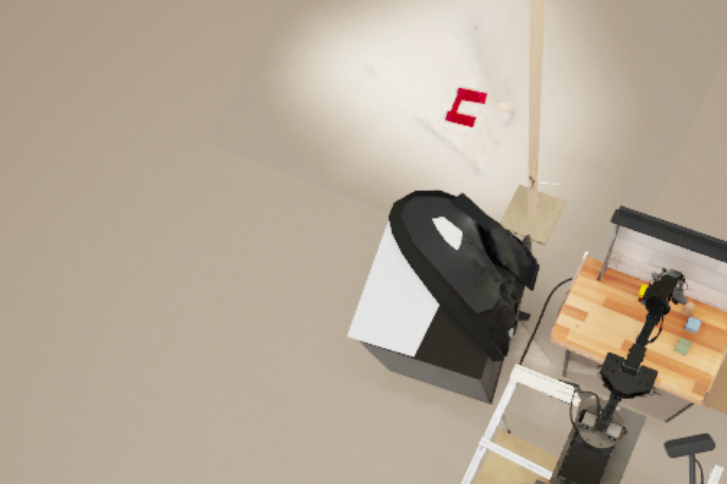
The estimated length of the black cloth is 0.48m.
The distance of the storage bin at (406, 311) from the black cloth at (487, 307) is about 0.25m.
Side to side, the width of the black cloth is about 0.28m.
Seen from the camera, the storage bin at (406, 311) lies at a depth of 2.06m.
